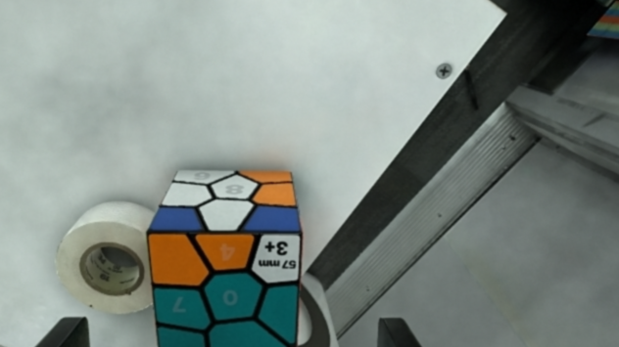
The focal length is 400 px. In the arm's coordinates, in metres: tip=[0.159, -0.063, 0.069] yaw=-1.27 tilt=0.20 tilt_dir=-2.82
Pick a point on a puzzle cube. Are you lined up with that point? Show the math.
Puzzle cube: pixel (239, 290)
Going straight down, the gripper lands at: (239, 279)
Error right in the image ≈ -0.001 m
Error up in the image ≈ -0.006 m
Image right, in the arm's axes = (cos(yaw), sin(yaw)) = (cos(-1.27), sin(-1.27)) = (0.296, -0.955)
Image up, in the arm's axes = (-sin(yaw), cos(yaw)) = (0.955, 0.296)
Move = error right * image right + error up * image up = -0.001 * (0.296, -0.955) + (-0.006) * (0.955, 0.296) = (-0.006, -0.001) m
New position = tip + move = (0.159, -0.063) + (-0.006, -0.001) = (0.153, -0.064) m
Distance to move = sqrt((-0.006)^2 + (-0.001)^2) = 0.006 m
Lined up (within 0.02 m)? 0.006 < 0.02, so yes
